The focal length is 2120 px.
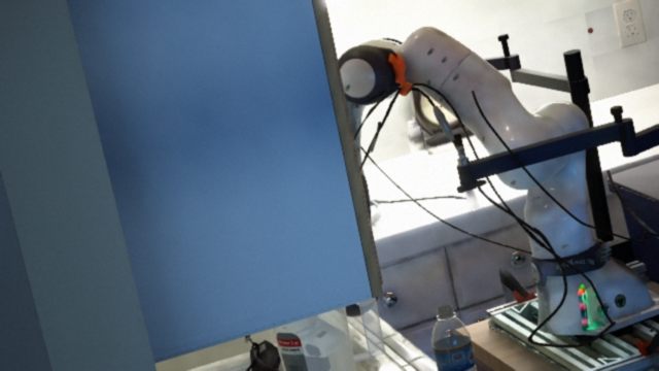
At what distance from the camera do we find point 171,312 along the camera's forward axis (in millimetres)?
2552

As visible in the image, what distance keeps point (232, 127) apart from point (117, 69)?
0.155 metres

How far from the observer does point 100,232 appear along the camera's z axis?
2442mm

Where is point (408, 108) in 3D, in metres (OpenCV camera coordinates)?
(0.190, -0.185, 5.127)

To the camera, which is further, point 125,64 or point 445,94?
point 445,94

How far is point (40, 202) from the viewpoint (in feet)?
7.928

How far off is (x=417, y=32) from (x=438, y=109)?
0.144 meters

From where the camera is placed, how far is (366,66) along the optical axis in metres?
3.670

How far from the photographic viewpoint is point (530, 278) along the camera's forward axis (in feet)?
15.181

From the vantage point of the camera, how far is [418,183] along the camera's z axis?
487.1 centimetres

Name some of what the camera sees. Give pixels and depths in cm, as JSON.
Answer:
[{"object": "clear water bottle", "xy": [453, 359], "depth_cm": 338.1}]

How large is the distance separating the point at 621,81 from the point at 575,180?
162.6 centimetres

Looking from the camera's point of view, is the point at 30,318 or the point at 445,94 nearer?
the point at 30,318

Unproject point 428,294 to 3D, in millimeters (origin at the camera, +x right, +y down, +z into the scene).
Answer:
(214, 234, 4564)

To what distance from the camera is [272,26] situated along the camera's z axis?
251.2 cm

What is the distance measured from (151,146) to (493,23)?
2.737 metres

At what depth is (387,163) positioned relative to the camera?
5105 mm

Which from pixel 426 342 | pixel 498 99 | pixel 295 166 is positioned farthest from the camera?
pixel 426 342
